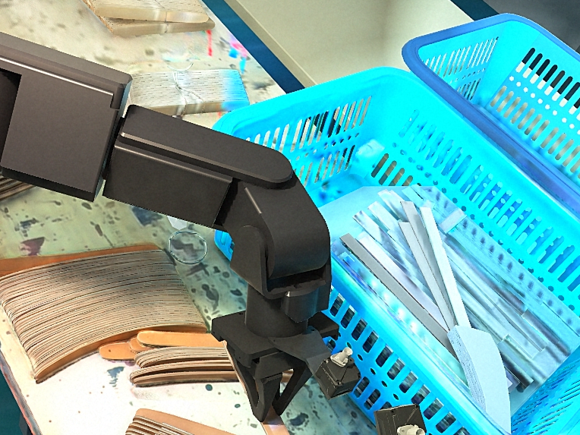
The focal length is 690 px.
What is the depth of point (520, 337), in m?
0.82
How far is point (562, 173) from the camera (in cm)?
129.0
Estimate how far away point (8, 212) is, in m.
0.84
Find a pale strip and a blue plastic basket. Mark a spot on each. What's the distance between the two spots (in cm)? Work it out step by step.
Pale strip: at (439, 317), depth ≈ 78.2 cm
Blue plastic basket: at (395, 90), depth ≈ 102.1 cm
Difference across the image ≈ 30.0 cm
Depth difference = 102.1 - 78.2 = 23.9 cm
Distance = √(difference across the image² + depth difference²) = √(30.0² + 23.9²) = 38.4 cm
